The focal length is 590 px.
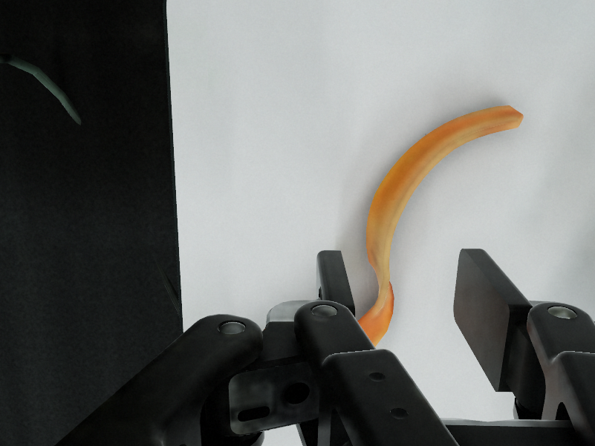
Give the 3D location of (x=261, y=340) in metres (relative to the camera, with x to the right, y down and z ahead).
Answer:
(-0.007, 0.023, 0.113)

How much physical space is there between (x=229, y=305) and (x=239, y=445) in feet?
0.331

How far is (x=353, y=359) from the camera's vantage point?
0.311 ft

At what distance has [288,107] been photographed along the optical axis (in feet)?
0.634

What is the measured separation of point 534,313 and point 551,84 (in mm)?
102

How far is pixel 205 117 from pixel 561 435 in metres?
0.141

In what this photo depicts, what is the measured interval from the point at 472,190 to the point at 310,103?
2.45 inches

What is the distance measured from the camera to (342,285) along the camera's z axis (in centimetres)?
13.8

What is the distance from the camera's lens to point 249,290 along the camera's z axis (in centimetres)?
21.2

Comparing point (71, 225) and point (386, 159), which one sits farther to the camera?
point (71, 225)

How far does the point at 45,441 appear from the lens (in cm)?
103.9

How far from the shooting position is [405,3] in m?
0.185

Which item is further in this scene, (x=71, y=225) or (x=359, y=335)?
(x=71, y=225)

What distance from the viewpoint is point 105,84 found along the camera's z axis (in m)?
0.857

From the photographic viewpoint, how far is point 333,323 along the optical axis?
11.4 cm

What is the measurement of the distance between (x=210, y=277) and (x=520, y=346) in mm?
115

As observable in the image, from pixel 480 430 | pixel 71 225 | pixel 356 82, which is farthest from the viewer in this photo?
pixel 71 225

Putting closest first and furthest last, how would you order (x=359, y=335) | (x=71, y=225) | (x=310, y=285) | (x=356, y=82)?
(x=359, y=335)
(x=356, y=82)
(x=310, y=285)
(x=71, y=225)

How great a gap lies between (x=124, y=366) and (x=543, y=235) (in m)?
0.910

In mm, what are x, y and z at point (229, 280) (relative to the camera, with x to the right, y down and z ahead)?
(-24, 21, 211)

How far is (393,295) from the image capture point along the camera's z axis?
0.695 feet

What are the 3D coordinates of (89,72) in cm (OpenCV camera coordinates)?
(-30.3, -22.0, 85.1)
